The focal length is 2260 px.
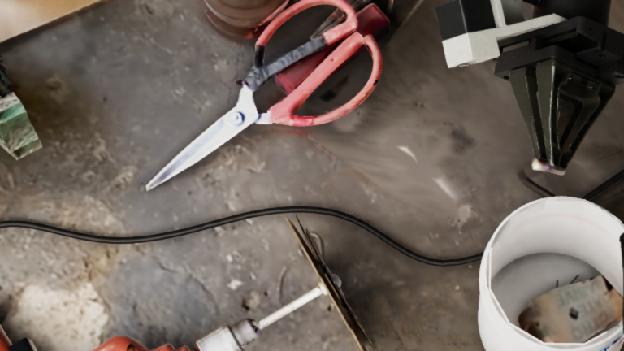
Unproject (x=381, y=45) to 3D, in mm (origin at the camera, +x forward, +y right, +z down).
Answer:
(1943, 60, -111)

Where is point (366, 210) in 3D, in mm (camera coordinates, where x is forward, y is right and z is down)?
(1902, 45, 30)

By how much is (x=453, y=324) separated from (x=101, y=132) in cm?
34.4

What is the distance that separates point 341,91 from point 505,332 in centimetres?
31.1

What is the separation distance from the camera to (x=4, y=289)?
1.90 m

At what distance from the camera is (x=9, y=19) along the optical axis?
1.96 m

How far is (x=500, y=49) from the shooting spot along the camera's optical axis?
66.26 inches

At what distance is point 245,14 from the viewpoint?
1.91 m

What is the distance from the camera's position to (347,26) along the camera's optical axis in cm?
190.0

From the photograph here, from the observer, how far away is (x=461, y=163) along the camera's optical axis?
1.91 metres

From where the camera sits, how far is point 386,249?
1.89 metres

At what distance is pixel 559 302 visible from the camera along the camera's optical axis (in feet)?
6.10

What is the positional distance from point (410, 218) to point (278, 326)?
0.471ft

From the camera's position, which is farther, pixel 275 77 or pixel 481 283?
pixel 275 77

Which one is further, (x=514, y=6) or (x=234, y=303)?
(x=234, y=303)

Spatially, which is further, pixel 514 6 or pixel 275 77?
pixel 275 77

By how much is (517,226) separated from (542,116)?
15.9cm
